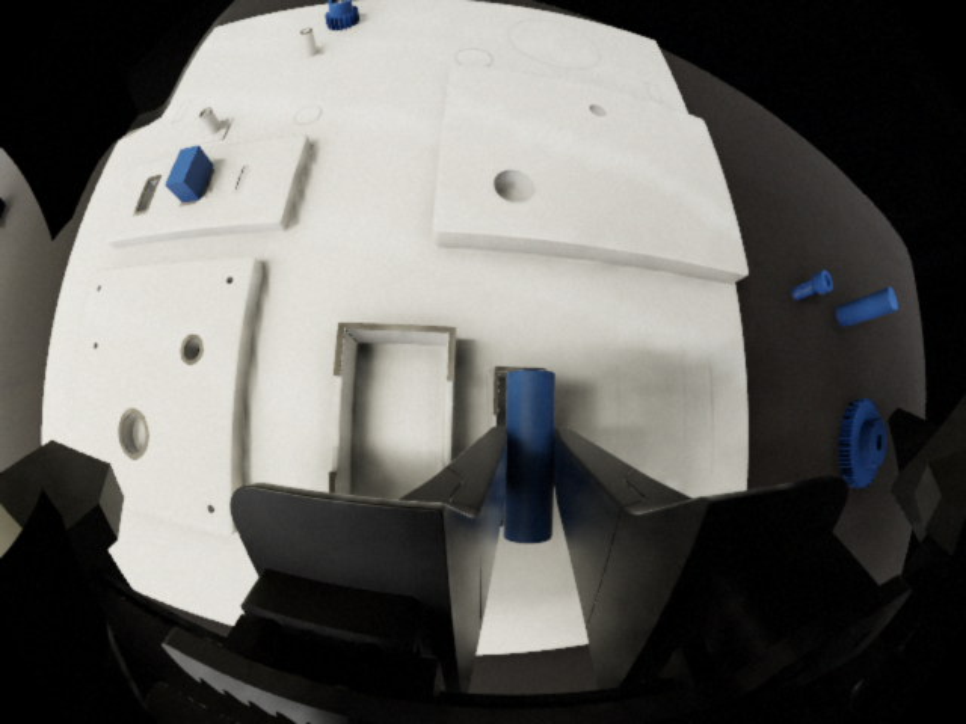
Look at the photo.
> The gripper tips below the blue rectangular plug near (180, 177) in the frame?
yes
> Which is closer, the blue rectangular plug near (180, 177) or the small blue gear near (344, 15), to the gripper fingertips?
blue rectangular plug
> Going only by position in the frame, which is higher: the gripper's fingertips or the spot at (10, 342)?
the spot at (10, 342)
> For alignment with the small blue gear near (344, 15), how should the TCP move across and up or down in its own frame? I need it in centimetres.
left 10.6 / up 22.1
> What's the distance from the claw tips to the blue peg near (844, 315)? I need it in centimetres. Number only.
25.0
